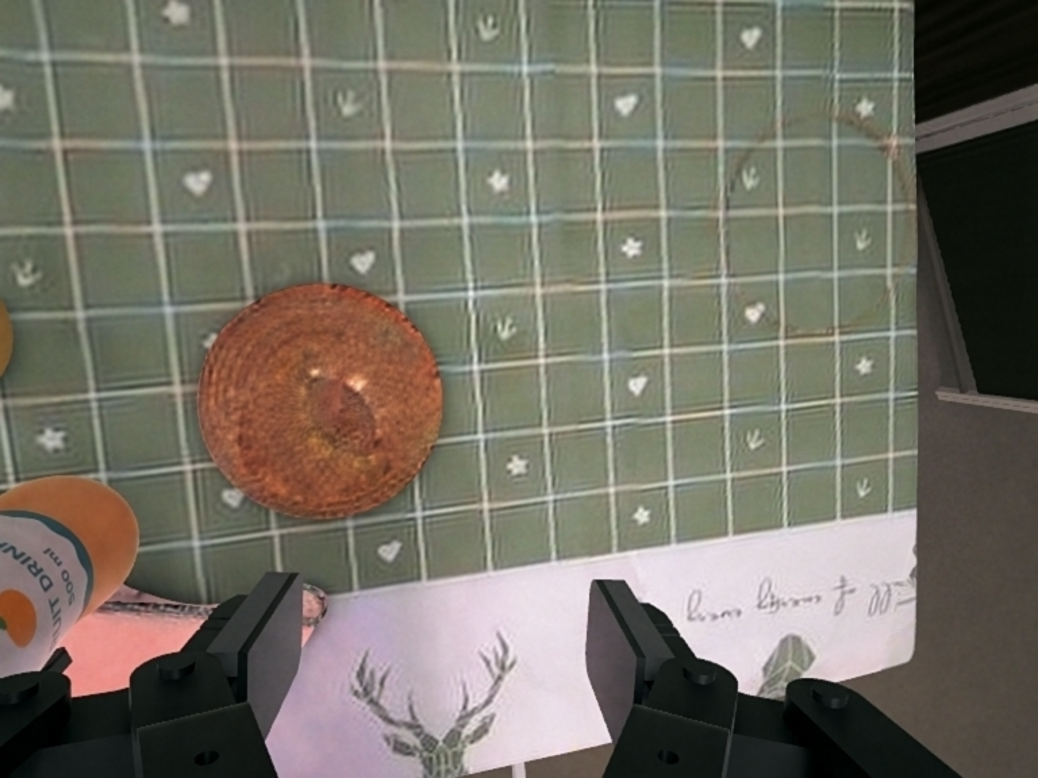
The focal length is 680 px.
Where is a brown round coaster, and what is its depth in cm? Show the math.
Pixel: (304, 415)
Opposite edges: (197, 401), (442, 401)
Size in pixels = 442 - 197 = 245 px
Physical size: about 15.4 cm
Depth = focal length * physical size / size in pixels = 680 * 15.4 / 245 = 42.7 cm
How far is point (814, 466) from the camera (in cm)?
54.4
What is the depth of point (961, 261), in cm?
128.1
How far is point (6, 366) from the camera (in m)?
0.40
